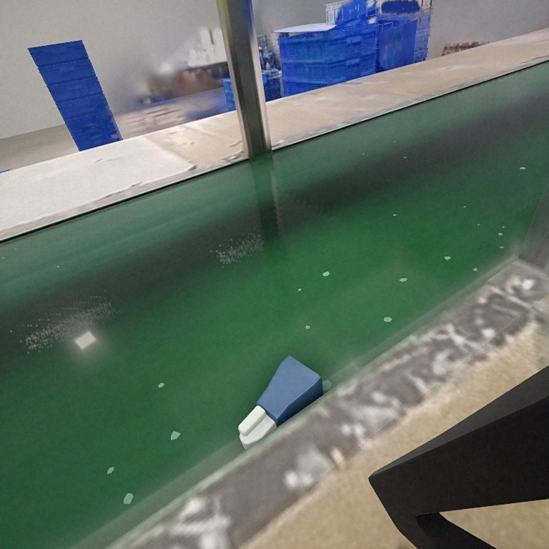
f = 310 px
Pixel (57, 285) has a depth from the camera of 30cm.
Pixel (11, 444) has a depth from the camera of 18cm.
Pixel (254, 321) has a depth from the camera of 23cm.
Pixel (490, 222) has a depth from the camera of 29cm.
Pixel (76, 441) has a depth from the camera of 18cm.
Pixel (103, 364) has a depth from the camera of 22cm.
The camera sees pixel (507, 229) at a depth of 27cm.
